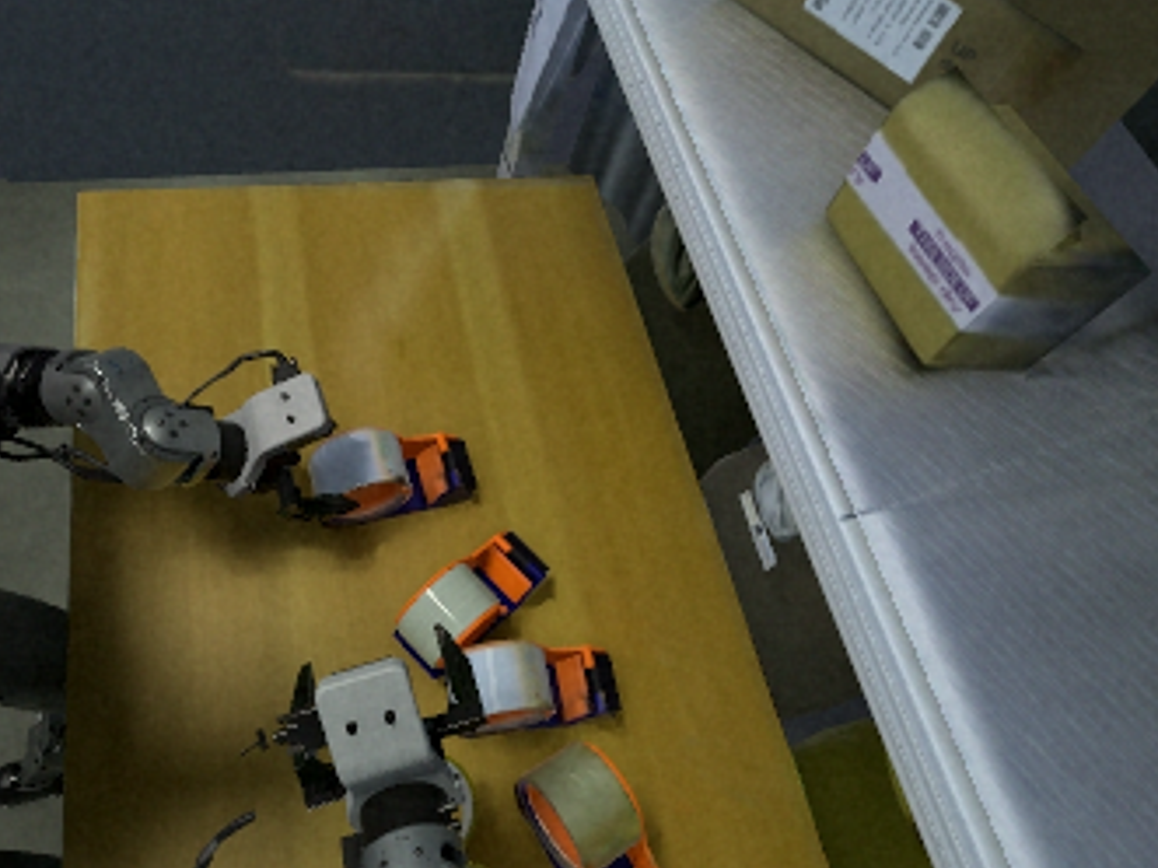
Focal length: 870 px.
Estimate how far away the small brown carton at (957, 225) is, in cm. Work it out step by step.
Actual span ≈ 20.3 cm
Edges: (878, 132), (1059, 344)
Span in the image = sqrt((1059 - 878)^2 + (344 - 132)^2) = 279 px
Depth = focal length * actual span / span in the image = 870 * 20.3 / 279 = 63.3 cm
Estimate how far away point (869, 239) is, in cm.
68.6
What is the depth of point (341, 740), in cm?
44.3
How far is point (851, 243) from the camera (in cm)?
70.6
